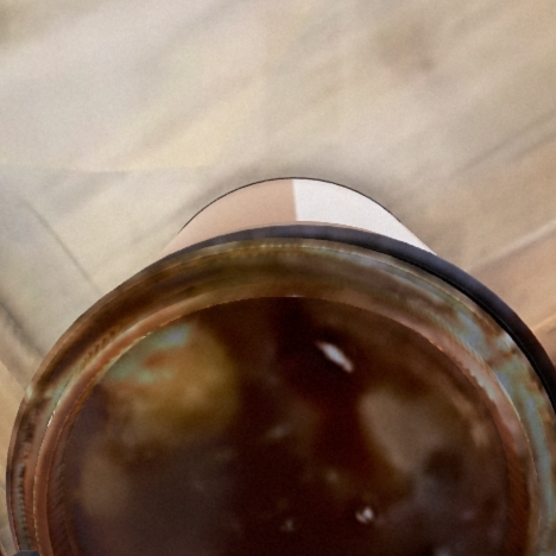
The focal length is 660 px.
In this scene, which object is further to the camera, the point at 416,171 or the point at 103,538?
the point at 416,171

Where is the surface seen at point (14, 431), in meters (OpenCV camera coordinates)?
(-0.049, 0.029, 0.122)

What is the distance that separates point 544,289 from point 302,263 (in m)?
0.160

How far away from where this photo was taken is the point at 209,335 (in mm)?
119

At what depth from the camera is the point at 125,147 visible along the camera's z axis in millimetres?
234

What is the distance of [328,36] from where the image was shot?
225 mm

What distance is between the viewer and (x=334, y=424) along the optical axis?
123 mm

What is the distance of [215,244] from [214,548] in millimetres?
61

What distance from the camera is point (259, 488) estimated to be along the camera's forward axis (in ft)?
0.414

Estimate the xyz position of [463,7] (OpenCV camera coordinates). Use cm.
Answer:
(6.1, -8.9, 22.3)

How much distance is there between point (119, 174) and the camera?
0.236m

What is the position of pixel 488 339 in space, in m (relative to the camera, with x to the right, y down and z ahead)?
(0.037, 0.011, 0.118)

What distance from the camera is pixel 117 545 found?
0.129m

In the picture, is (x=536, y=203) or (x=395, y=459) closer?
(x=395, y=459)

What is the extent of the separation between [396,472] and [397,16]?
15.9 cm

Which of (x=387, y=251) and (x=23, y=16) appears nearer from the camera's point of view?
(x=387, y=251)

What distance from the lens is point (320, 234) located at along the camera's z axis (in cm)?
11.6

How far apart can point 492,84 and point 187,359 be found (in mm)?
161

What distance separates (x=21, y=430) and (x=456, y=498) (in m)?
0.083

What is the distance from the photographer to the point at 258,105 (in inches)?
9.07
